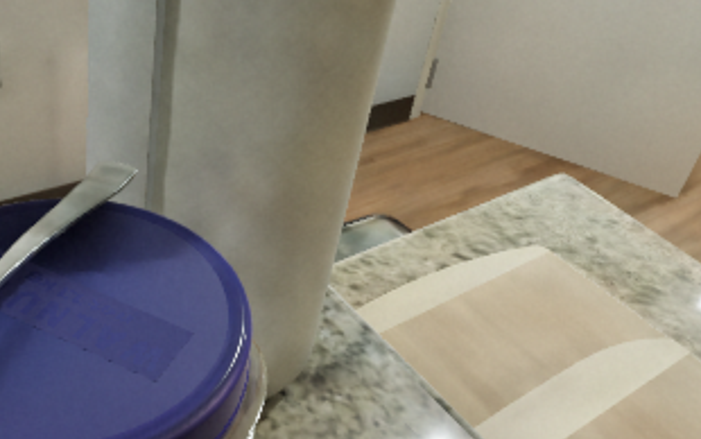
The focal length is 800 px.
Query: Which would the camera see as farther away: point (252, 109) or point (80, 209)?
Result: point (252, 109)
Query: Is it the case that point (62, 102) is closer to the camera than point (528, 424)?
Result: no
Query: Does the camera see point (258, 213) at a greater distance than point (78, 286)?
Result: yes
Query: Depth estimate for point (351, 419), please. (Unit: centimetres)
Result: 44.7cm
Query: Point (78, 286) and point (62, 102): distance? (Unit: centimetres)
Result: 170.2cm
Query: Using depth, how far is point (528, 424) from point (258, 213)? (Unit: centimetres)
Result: 32.6cm
